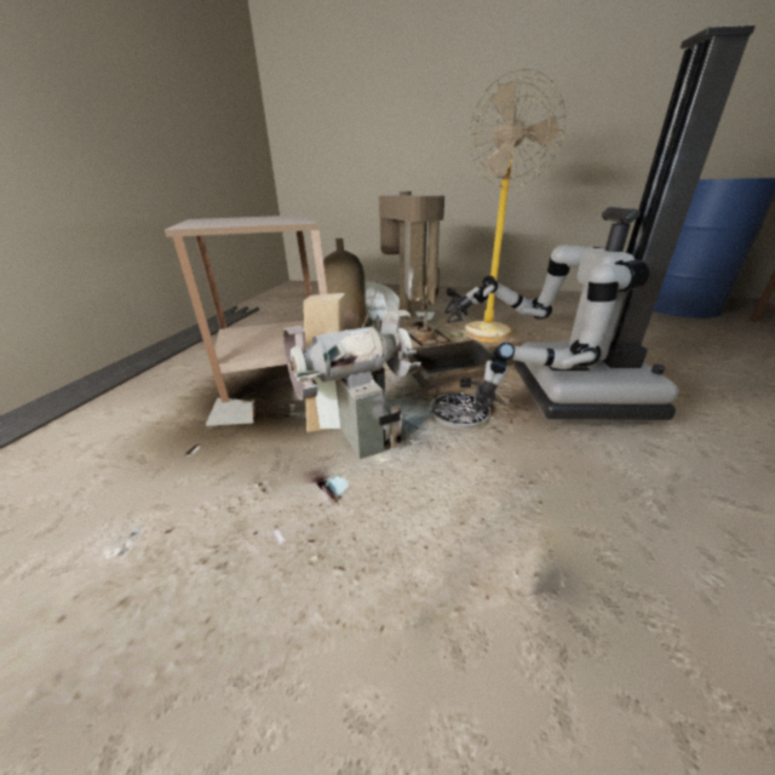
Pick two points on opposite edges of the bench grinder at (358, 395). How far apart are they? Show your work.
True span ≈ 45.9 cm
Opposite edges: (348, 330), (368, 456)
Span in the image = √((368 - 348)² + (456 - 330)²) = 128 px
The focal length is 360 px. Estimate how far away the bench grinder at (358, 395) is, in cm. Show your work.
Depth = focal length · true span / span in the image = 360 · 45.9 / 128 = 129.1 cm
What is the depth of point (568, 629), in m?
0.791
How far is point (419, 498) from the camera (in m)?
1.133
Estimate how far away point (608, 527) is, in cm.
102.4
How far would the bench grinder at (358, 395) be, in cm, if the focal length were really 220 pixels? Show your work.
Depth = focal length · true span / span in the image = 220 · 45.9 / 128 = 78.9 cm
